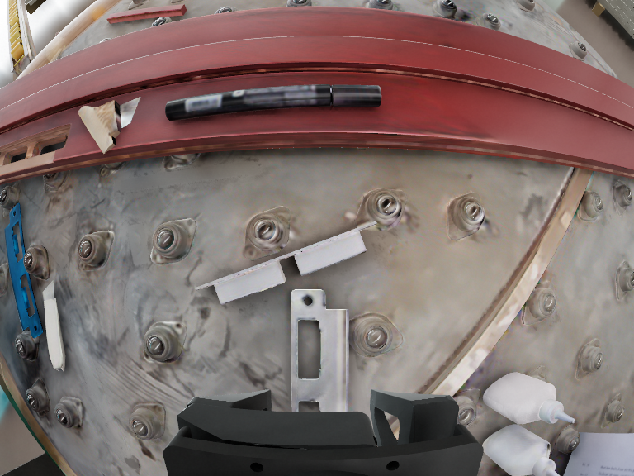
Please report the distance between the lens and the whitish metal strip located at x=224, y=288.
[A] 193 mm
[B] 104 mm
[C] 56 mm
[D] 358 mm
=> A
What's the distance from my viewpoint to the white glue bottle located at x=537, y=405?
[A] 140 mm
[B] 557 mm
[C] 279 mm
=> A
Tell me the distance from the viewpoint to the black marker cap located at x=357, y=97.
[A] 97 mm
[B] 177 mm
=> B
